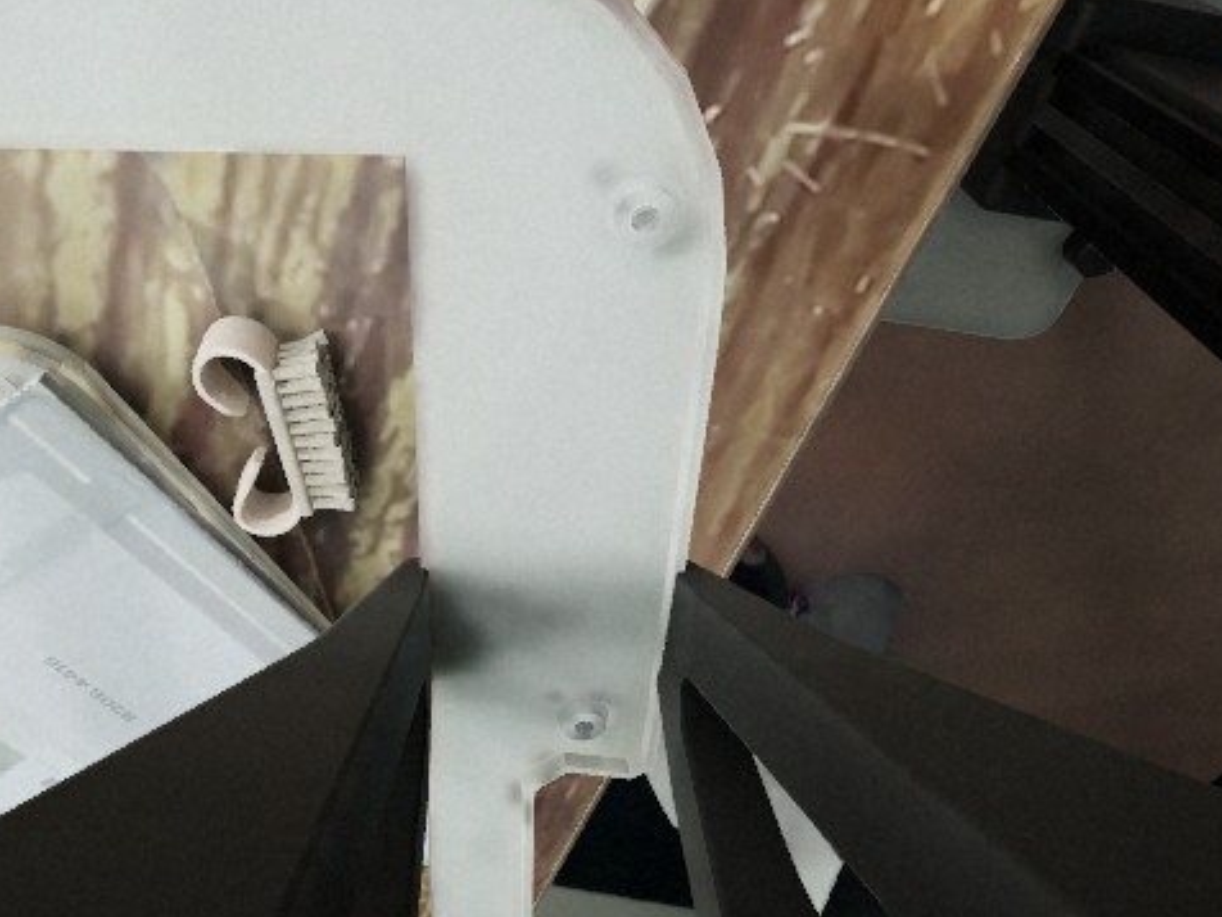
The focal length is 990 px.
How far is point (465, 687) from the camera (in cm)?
11.7
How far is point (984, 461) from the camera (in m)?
1.247
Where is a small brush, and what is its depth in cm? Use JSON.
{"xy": [291, 376], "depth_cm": 24.4}
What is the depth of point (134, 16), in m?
0.072
